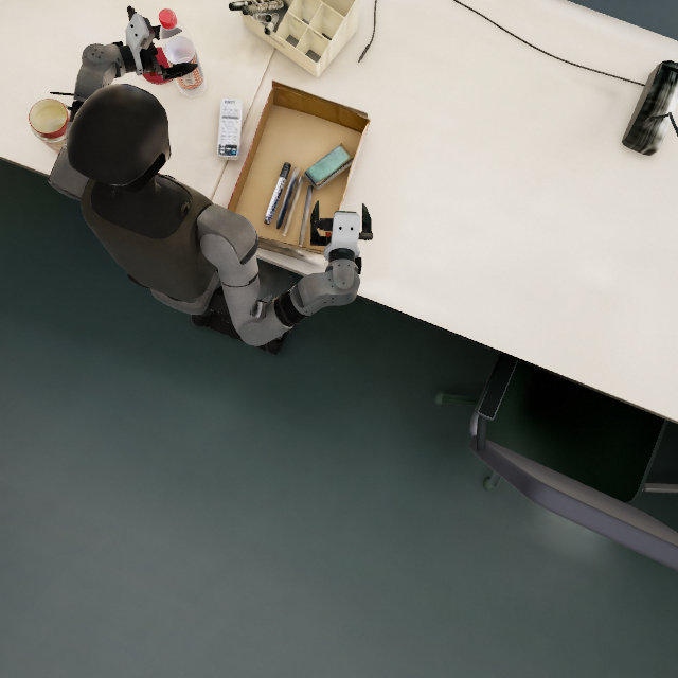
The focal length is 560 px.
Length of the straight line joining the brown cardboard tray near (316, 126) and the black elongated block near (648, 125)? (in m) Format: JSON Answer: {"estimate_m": 0.74}
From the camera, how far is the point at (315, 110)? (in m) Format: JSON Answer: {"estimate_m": 1.25}
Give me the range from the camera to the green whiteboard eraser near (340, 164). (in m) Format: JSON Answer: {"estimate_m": 1.23}
